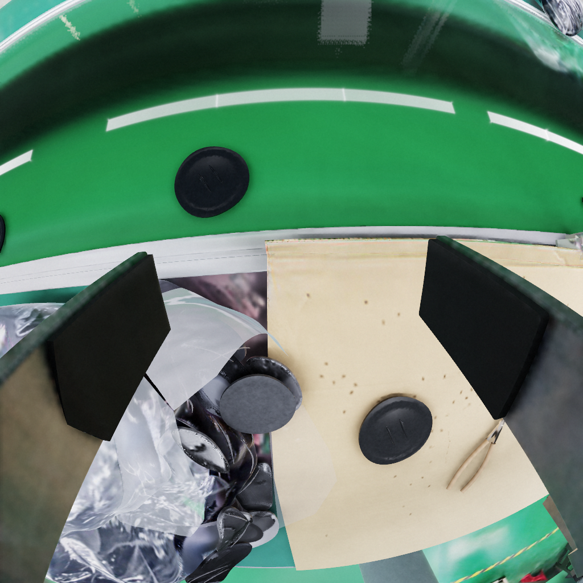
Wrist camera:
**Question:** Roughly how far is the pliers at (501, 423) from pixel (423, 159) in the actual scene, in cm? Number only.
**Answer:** 33.5

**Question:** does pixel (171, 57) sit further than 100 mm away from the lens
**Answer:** Yes.

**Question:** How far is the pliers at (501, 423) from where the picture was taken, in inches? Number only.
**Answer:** 10.4

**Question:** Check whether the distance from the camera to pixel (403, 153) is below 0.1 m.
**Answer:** No.

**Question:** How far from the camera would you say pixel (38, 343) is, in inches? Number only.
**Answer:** 1.5

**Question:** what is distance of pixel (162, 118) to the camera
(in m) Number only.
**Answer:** 0.290

